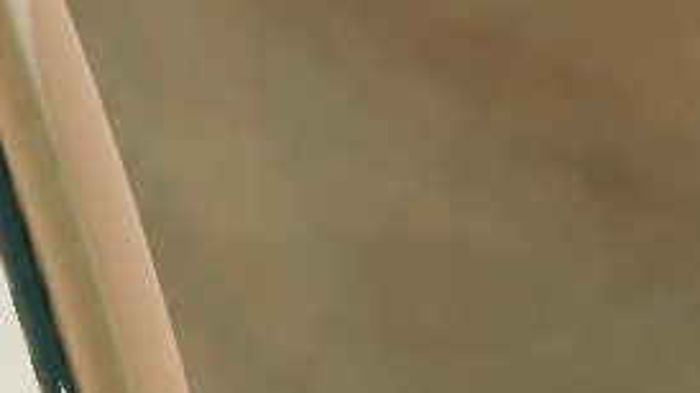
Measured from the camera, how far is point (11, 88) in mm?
67

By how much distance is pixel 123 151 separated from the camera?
24.1 cm

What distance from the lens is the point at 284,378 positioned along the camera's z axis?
0.234 meters

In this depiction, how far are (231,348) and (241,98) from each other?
0.035 metres

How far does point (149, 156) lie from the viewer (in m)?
0.238

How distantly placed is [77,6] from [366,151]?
48 millimetres

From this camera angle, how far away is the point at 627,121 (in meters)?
0.190

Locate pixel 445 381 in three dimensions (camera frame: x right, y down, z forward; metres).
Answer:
(0.011, 0.022, 0.216)

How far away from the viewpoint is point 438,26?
0.202m

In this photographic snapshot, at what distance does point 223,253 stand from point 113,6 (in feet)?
0.114

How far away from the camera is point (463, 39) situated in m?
0.200

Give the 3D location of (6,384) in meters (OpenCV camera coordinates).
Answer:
(-0.023, 0.012, 0.119)

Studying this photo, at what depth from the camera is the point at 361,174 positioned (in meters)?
0.216

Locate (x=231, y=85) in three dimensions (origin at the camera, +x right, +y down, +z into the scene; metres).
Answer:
(-0.015, -0.014, 0.225)

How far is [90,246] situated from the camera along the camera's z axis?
0.069m
